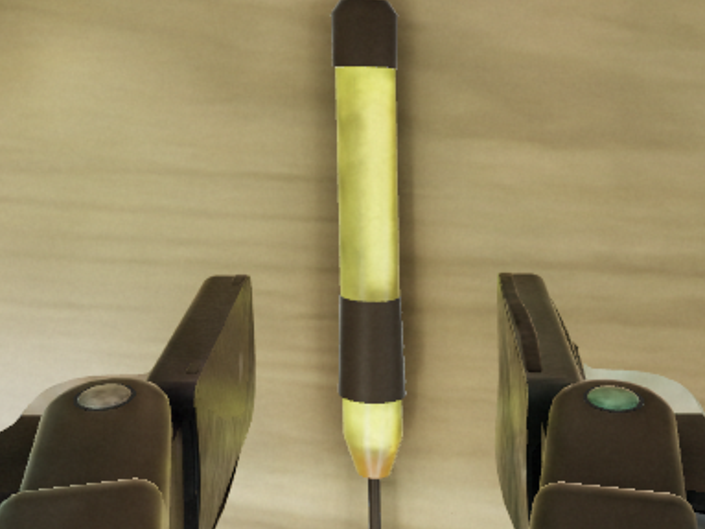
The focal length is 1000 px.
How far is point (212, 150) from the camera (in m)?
0.207
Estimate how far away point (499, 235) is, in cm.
20.8
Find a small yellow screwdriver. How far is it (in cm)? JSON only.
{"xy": [367, 26], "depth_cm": 19.4}
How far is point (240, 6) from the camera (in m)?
0.205
